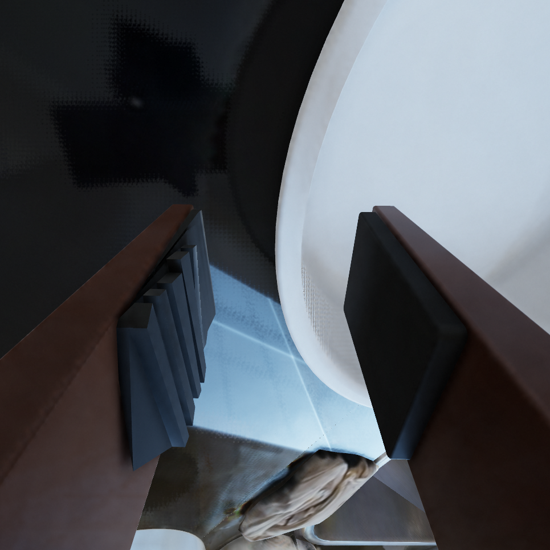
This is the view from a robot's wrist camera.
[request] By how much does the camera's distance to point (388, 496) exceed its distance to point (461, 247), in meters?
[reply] Just about 0.337 m.
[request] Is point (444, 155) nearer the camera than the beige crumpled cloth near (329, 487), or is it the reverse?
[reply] point (444, 155)
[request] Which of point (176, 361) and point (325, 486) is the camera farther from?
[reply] Point (325, 486) is the more distant one.
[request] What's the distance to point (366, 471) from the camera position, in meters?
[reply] 0.255 m.
